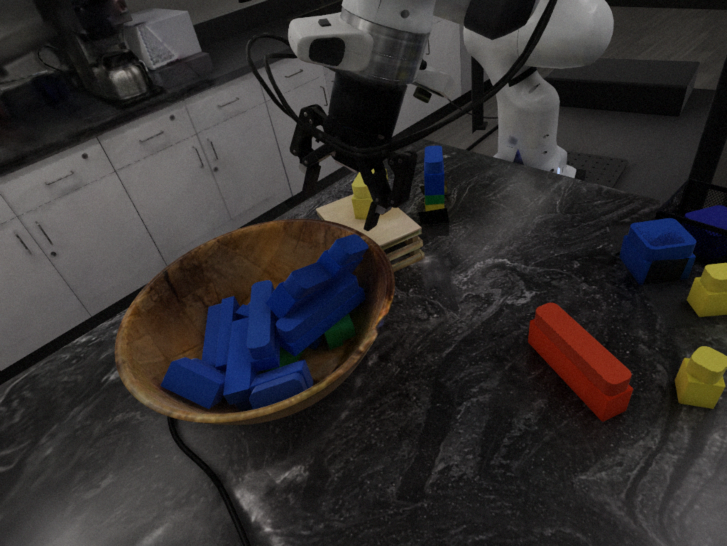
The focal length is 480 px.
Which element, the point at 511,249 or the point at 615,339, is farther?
the point at 511,249

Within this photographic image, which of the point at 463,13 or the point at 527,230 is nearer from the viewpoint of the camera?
the point at 463,13

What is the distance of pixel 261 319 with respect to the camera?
0.59m

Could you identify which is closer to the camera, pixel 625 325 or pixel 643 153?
pixel 625 325

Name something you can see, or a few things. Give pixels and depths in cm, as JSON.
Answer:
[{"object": "orange-red block", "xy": [555, 333], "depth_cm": 52.7}, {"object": "coffee pot", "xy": [133, 77], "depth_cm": 205.7}, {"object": "long blue block", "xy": [317, 306], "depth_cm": 59.1}]

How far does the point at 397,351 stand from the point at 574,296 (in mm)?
251

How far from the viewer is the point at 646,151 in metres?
1.20

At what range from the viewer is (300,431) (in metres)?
0.55

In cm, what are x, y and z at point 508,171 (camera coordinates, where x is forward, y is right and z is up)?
(91.2, 27.8, 19.4)

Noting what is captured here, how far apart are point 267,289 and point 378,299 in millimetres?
150

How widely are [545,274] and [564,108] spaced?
39.33 inches

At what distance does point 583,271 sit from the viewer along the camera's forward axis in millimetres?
673

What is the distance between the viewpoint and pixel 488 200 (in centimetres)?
84.7

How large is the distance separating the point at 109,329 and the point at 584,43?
862 millimetres

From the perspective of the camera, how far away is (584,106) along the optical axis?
4.706ft

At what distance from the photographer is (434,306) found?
667 mm

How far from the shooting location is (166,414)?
1.579 feet

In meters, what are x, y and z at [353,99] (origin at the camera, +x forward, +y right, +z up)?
(0.467, -0.009, 0.170)
